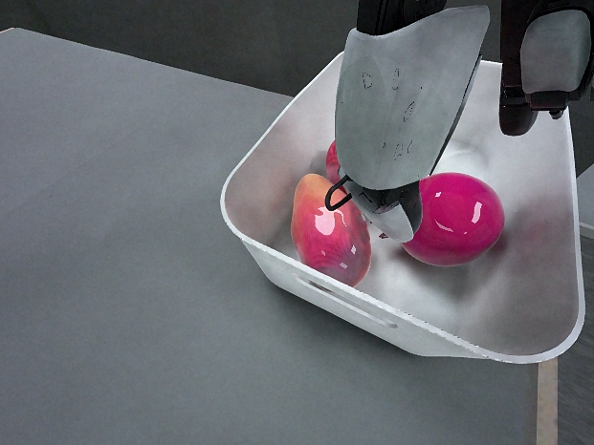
[INFO] depth of point (121, 102): 16.9 in
[INFO] depth reading for point (418, 334): 5.4 in
[INFO] farther target (point (584, 202), point (473, 8)): point (584, 202)
[INFO] point (244, 272) z distance from camera: 9.5 in
[INFO] point (209, 257) distance from lens: 10.0 in
[INFO] sensor-to-point (224, 272) distance: 9.6 in
[INFO] 3D dist point (473, 8) to point (584, 202): 57.2 in
